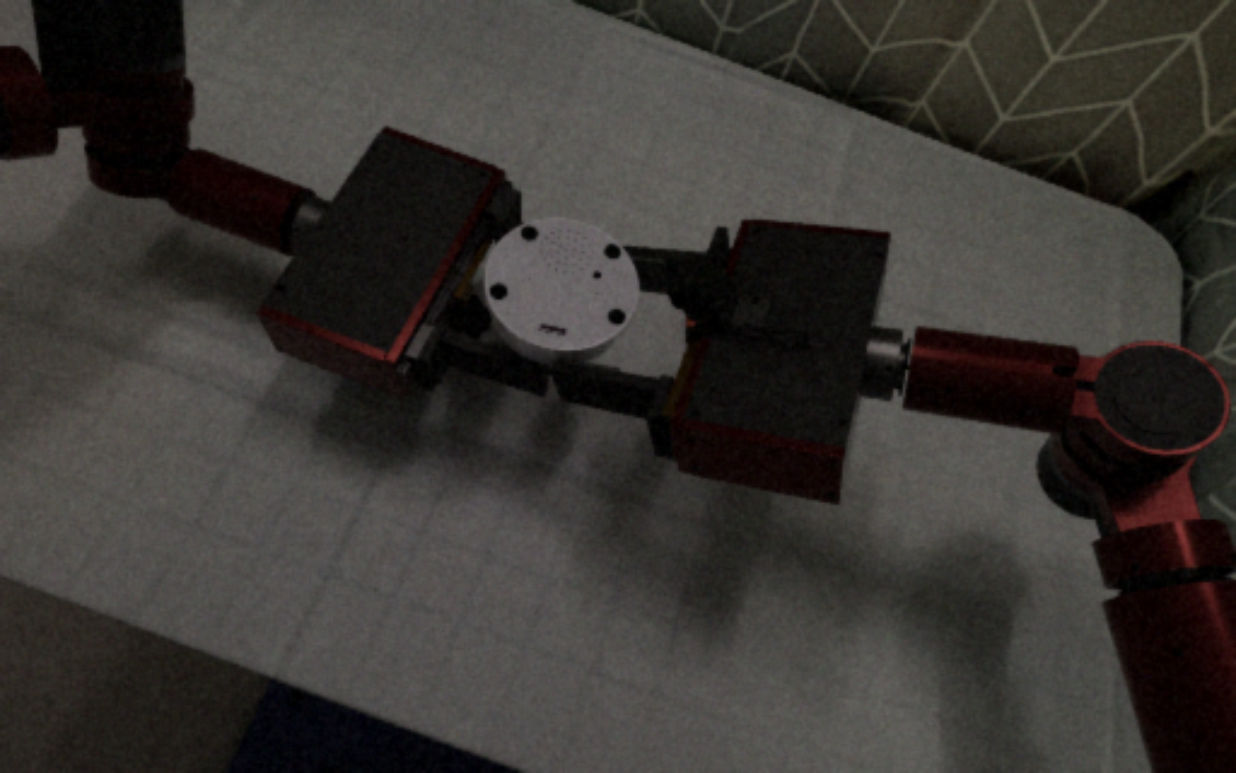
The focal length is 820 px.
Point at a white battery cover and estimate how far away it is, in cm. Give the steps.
Position in the image: (525, 312)
Endpoints: (511, 300), (600, 318)
Size in the image = sqrt((600 - 511)**2 + (318 - 300)**2) = 91 px
True size ~ 4.9 cm
Distance from the camera = focal length * true size / size in the image = 820 * 4.9 / 91 = 44.2 cm
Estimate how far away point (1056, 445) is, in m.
0.432
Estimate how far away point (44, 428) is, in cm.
50.7
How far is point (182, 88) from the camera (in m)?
0.487
